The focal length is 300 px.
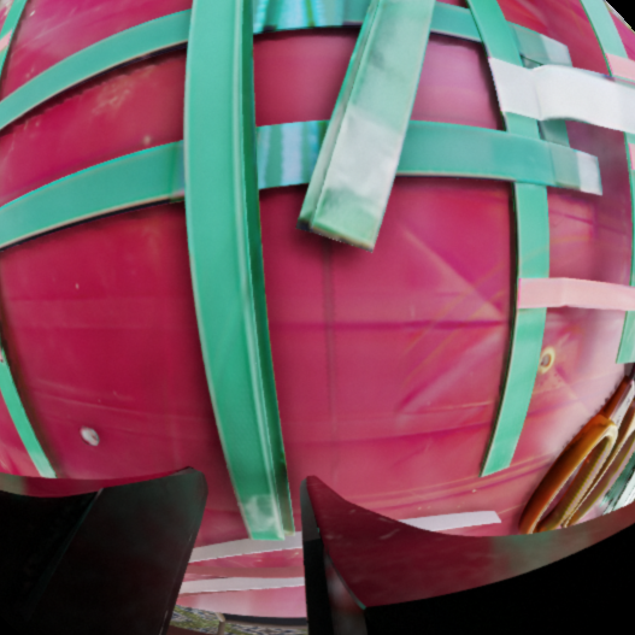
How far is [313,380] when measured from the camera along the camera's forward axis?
0.089 meters

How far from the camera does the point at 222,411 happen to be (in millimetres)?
80

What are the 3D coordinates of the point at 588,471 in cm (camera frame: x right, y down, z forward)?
(16.6, 9.5, 11.1)

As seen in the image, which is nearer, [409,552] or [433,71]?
[409,552]

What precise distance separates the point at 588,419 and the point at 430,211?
0.149 metres

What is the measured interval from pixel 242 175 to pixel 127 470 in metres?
0.120

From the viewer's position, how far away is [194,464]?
95 mm

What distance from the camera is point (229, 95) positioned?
0.193 feet

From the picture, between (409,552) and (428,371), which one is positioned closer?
(409,552)

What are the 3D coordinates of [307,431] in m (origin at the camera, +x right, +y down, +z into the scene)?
(-0.003, 0.038, 0.094)

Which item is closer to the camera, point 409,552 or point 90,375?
point 409,552

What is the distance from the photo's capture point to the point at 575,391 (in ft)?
0.334

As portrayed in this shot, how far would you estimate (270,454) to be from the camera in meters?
0.085

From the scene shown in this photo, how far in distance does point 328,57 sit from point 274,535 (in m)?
0.168

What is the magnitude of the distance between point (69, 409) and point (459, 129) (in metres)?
0.171

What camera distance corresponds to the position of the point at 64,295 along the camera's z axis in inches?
3.01

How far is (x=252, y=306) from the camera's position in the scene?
0.073 metres
